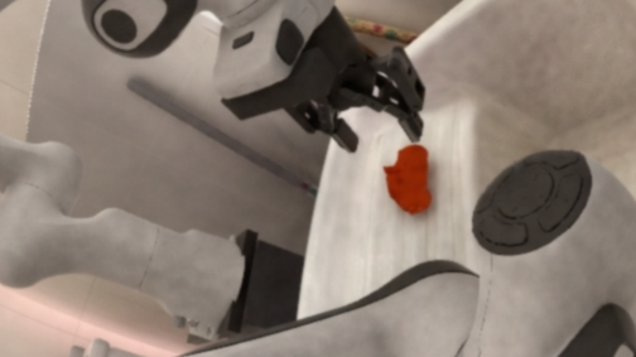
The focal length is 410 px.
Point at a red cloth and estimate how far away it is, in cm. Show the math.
Location: (410, 164)
Endpoints: (386, 182), (426, 178)
Span in pixels = √((426 - 386)² + (182 - 178)²) = 40 px
True span ≈ 4.9 cm
Depth = focal length · true span / span in pixels = 410 · 4.9 / 40 = 50.2 cm
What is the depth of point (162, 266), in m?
0.555
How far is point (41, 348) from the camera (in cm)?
147.4
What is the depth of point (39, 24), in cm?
58.8
